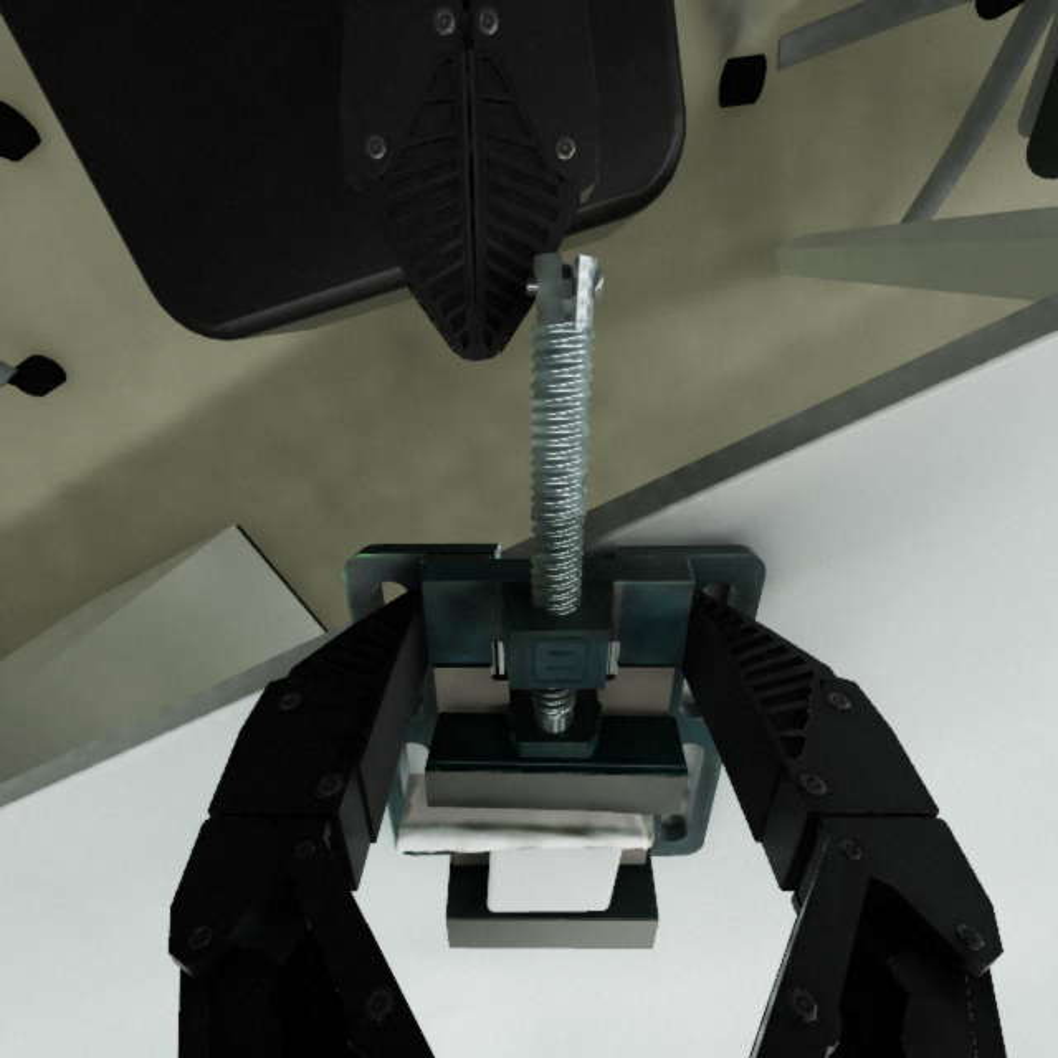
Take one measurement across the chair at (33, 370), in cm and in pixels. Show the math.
True size ≈ 6.6 cm
Opposite edges: (33, 355), (33, 396)
Size in the image = 396 − 355 = 41 px
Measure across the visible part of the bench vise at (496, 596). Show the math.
True size ≈ 11.0 cm
Opposite edges: (346, 562), (685, 640)
Size in the image = √((685 − 346)² + (640 − 562)²) = 348 px
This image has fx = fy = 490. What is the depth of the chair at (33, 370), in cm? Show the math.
Depth = focal length × true size ÷ size in the image = 490 × 6.6 ÷ 41 = 78.9 cm
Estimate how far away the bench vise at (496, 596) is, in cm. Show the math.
Depth = focal length × true size ÷ size in the image = 490 × 11.0 ÷ 348 = 15.5 cm
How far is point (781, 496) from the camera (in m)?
0.158
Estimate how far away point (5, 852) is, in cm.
23.5
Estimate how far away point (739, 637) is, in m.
0.136
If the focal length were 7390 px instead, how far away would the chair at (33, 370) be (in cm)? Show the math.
Depth = focal length × true size ÷ size in the image = 7390 × 6.6 ÷ 41 = 1189.6 cm
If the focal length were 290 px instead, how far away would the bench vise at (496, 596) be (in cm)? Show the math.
Depth = focal length × true size ÷ size in the image = 290 × 11.0 ÷ 348 = 9.2 cm
